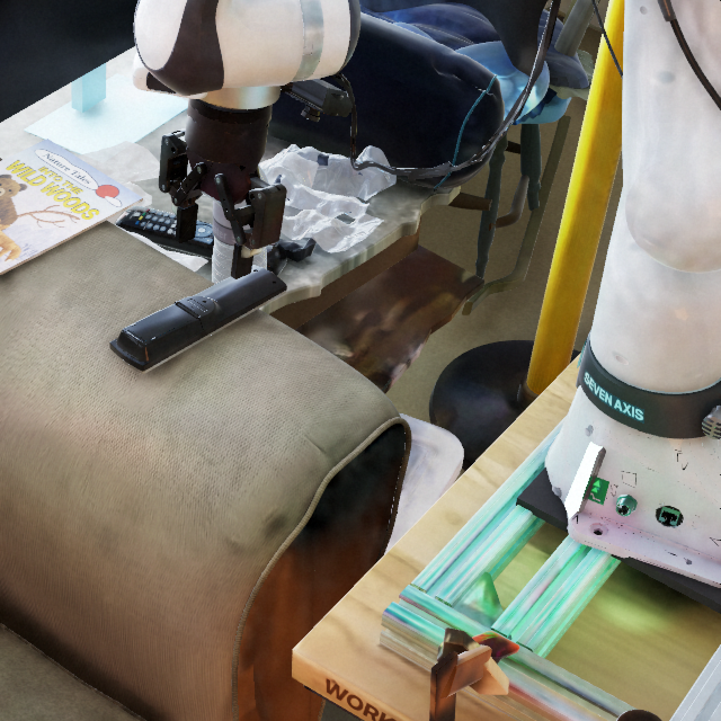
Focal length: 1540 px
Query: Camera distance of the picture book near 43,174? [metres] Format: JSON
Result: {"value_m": 1.68}
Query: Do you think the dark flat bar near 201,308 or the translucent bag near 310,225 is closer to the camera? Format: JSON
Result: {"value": "dark flat bar"}
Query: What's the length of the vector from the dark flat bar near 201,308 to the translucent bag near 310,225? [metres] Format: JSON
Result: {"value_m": 0.36}
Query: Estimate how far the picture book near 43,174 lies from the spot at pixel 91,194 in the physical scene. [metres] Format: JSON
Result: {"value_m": 0.06}
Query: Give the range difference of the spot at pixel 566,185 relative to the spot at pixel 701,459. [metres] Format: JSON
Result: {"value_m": 1.91}
